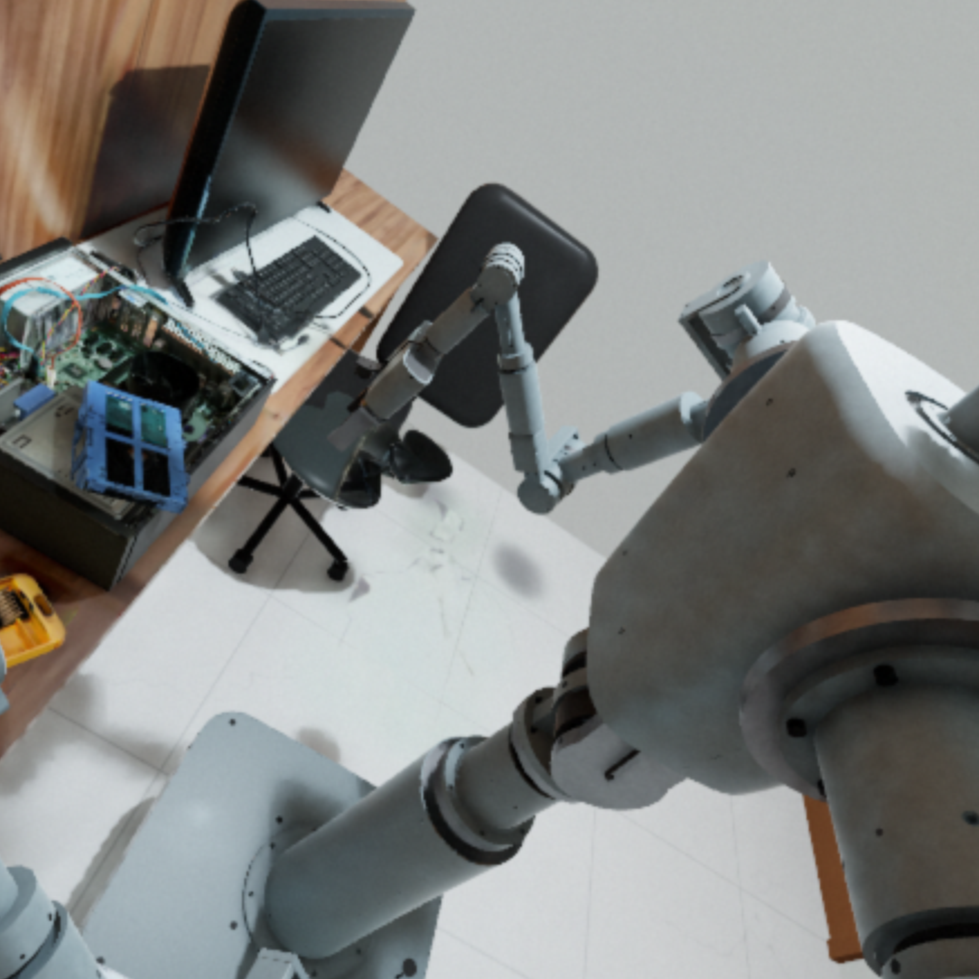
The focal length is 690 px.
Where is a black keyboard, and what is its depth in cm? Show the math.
Position in the image: (319, 263)
Edge pixels: (276, 257), (321, 311)
Apparent size = sqrt((321 - 276)^2 + (311 - 257)^2) = 70 px
Real size ≈ 14.7 cm
Distance from the camera = focal length * real size / apparent size = 690 * 14.7 / 70 = 144.9 cm
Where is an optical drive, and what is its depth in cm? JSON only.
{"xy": [28, 435], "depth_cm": 77.0}
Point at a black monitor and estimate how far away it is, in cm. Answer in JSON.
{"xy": [290, 84], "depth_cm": 111.0}
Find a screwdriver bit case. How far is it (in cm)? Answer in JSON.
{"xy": [19, 632], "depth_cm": 72.9}
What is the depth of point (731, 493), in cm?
50.2
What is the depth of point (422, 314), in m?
1.930
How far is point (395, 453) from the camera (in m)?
1.627
